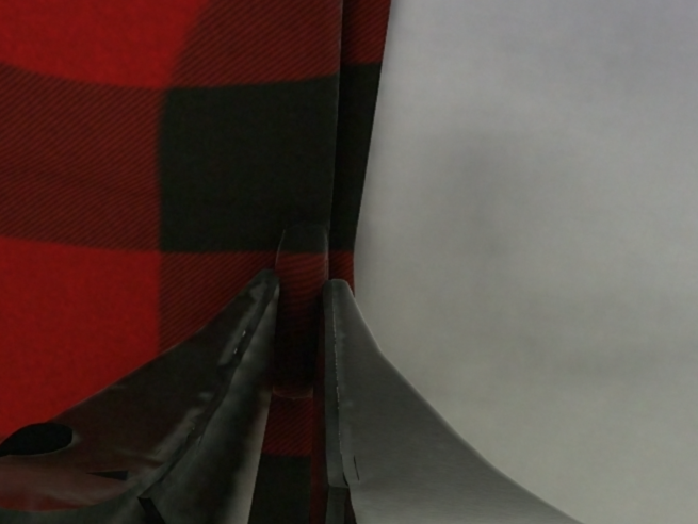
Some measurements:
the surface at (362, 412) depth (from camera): 8.3 cm
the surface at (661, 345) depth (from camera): 16.0 cm
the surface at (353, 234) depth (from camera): 15.4 cm
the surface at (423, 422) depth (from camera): 8.2 cm
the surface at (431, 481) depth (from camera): 6.5 cm
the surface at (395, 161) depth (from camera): 15.3 cm
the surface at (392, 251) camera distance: 15.9 cm
